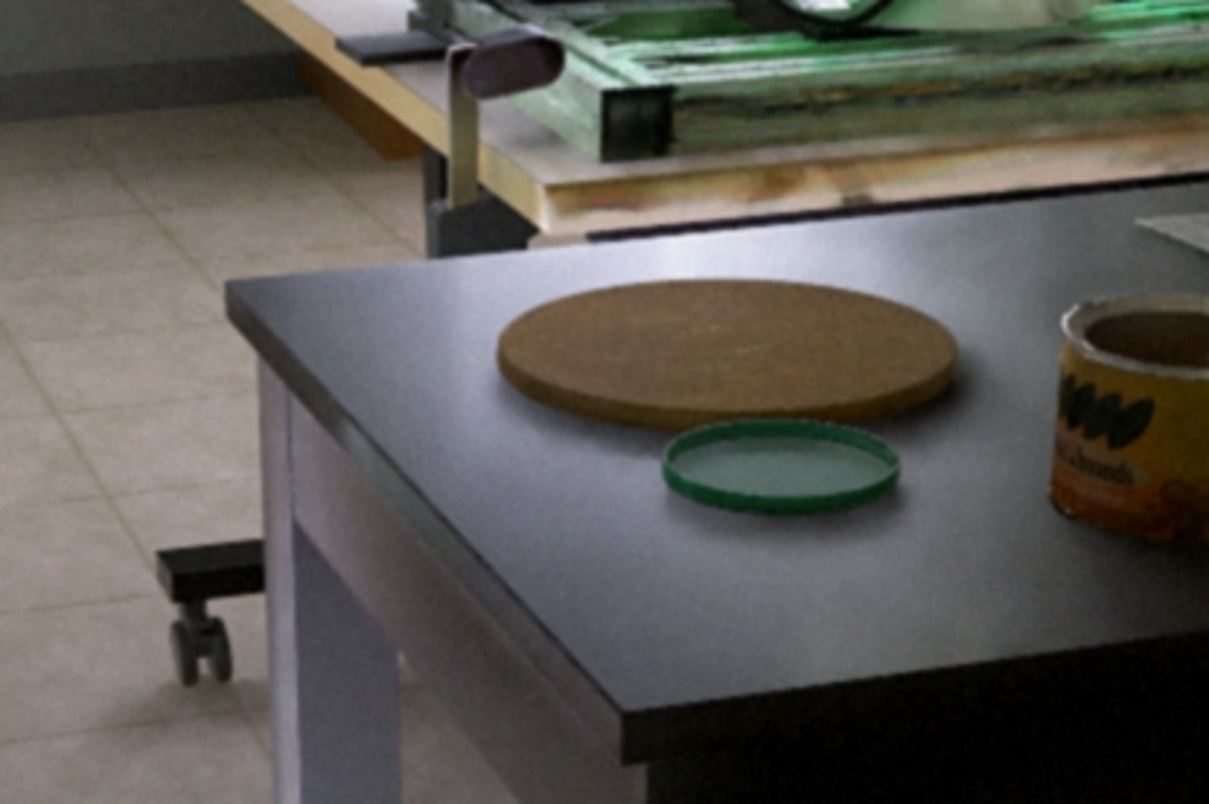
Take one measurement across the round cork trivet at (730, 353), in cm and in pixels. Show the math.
True size ≈ 18.4 cm
Endpoints: (498, 364), (958, 343)
Apparent size = √((958 - 498)² + (364 - 343)²) = 460 px
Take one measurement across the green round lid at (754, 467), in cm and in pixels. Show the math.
True size ≈ 8.8 cm
Endpoints: (662, 467), (900, 467)
Apparent size = 900 - 662 = 238 px
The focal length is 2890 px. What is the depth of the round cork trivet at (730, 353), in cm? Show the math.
Depth = focal length × true size / apparent size = 2890 × 18.4 / 460 = 115.6 cm
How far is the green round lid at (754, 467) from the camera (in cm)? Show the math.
Depth = focal length × true size / apparent size = 2890 × 8.8 / 238 = 106.9 cm
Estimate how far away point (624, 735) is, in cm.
86.2
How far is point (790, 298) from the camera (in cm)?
121.9
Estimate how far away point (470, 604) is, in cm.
104.3
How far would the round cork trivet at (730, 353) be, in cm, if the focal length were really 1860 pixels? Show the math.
Depth = focal length × true size / apparent size = 1860 × 18.4 / 460 = 74.4 cm
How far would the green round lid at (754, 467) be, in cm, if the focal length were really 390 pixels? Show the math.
Depth = focal length × true size / apparent size = 390 × 8.8 / 238 = 14.4 cm
